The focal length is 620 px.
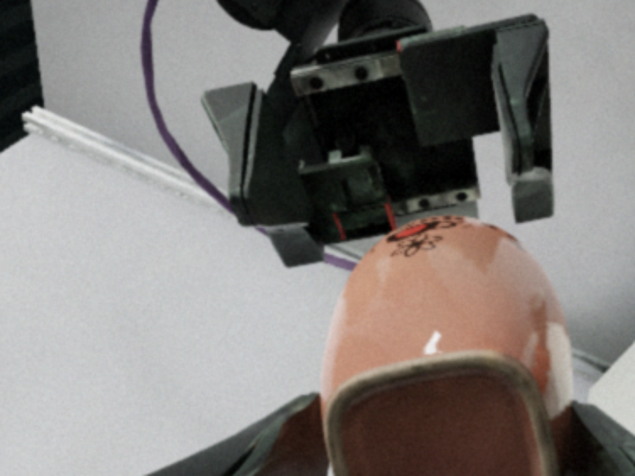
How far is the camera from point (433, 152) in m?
0.32

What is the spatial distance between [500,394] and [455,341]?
1.3cm

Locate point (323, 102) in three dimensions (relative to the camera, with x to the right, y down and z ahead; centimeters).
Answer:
(0.5, -6.4, 30.2)

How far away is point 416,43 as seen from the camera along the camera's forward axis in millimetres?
259

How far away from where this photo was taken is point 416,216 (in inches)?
13.56

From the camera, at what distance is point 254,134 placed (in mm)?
240

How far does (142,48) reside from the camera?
0.38m

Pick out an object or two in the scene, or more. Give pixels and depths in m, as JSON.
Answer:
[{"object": "pink mug", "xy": [468, 357], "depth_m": 0.106}]

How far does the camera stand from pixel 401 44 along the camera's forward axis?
0.867 feet

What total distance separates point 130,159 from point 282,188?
31.07 inches

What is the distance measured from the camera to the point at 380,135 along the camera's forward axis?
12.09 inches

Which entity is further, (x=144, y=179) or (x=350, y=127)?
(x=144, y=179)

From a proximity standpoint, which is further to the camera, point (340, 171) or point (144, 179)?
point (144, 179)

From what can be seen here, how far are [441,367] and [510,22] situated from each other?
0.19 meters

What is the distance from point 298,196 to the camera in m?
0.28

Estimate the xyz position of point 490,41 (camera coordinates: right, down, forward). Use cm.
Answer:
(7.3, -8.2, 25.5)

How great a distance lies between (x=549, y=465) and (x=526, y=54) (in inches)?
6.69
